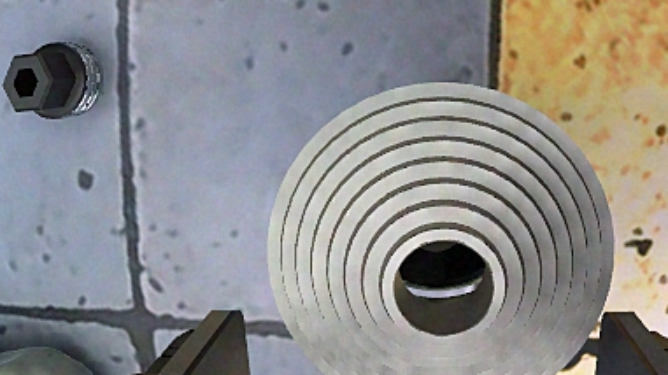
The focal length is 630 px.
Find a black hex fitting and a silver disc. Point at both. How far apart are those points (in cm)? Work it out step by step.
Black hex fitting: pixel (60, 79), depth ≈ 21.0 cm
Silver disc: pixel (421, 134), depth ≈ 12.1 cm
Gap across the image ≈ 14.6 cm
Depth gap = 21.0 - 12.1 = 8.9 cm
Straight-line distance = √(gap across the image² + depth gap²) = √(14.6² + 8.9²) = 17.1 cm
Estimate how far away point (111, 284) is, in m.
0.27
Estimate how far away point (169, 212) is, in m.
0.26
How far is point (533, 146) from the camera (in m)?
0.12
